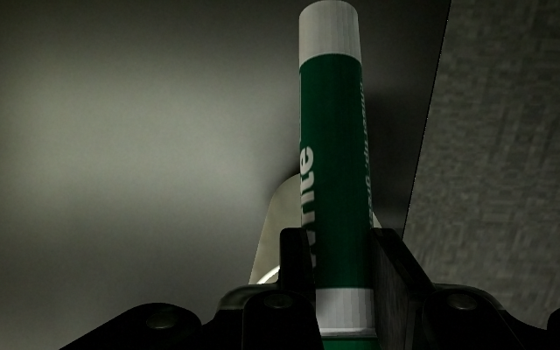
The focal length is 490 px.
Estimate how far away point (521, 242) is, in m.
1.242
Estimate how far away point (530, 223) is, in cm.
121.6
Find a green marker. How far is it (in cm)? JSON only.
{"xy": [337, 226], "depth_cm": 12.1}
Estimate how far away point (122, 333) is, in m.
0.073
